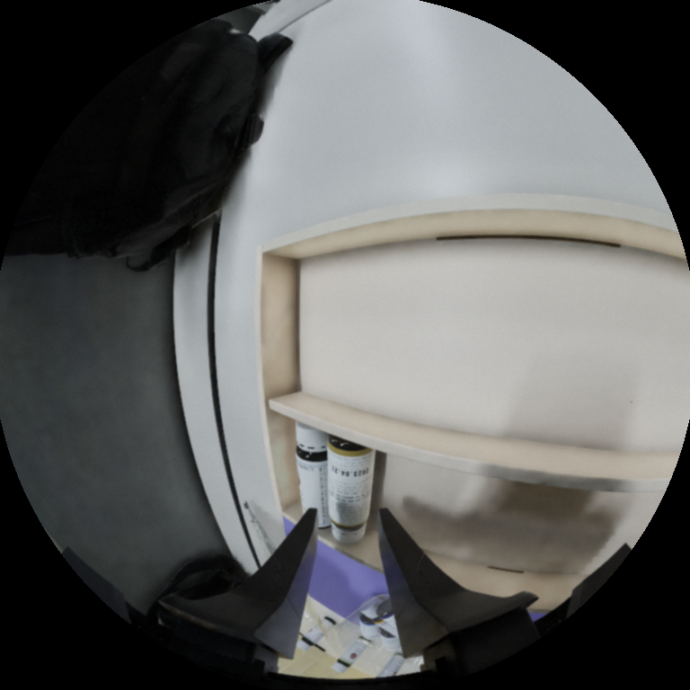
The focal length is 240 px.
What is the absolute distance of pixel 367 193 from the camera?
10.7cm

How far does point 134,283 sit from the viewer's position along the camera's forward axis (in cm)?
26.1

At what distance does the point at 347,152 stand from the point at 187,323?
0.277 m

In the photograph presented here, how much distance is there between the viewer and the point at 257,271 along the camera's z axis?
119 millimetres

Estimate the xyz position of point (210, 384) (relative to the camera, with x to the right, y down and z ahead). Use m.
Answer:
(-0.152, 0.045, 0.244)

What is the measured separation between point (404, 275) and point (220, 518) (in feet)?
1.851

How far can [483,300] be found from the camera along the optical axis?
0.081m

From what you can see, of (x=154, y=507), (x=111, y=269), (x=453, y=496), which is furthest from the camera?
(x=154, y=507)

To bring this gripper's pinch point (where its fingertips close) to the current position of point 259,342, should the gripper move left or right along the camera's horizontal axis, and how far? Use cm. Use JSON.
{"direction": "left", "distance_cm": 4.7}

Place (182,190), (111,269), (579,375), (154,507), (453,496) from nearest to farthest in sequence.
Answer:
(579,375) < (453,496) < (182,190) < (111,269) < (154,507)

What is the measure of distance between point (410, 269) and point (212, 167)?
0.667 ft

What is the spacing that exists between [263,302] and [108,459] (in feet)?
1.409

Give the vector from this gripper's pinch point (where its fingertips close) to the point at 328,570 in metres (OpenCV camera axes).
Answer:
(-0.018, 0.148, 0.076)

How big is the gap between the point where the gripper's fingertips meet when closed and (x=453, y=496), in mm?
52

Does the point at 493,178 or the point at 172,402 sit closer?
the point at 493,178

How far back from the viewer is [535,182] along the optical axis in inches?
2.39

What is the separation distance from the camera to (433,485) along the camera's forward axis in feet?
0.329

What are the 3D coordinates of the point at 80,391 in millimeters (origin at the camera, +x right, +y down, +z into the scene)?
(-394, 69, 201)

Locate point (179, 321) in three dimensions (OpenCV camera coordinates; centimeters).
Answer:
(-24.1, -3.5, 29.6)

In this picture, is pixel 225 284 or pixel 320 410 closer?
pixel 320 410

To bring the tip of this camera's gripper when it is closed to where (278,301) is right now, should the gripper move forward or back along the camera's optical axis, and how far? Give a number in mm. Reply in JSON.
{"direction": "forward", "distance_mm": 34}

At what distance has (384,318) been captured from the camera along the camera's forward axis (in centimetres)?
10.8

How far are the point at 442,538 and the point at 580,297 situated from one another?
0.136 meters

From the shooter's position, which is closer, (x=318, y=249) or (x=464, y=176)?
(x=464, y=176)

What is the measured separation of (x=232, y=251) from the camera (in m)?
0.185

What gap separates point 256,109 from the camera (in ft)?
0.509

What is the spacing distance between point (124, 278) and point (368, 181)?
367 mm
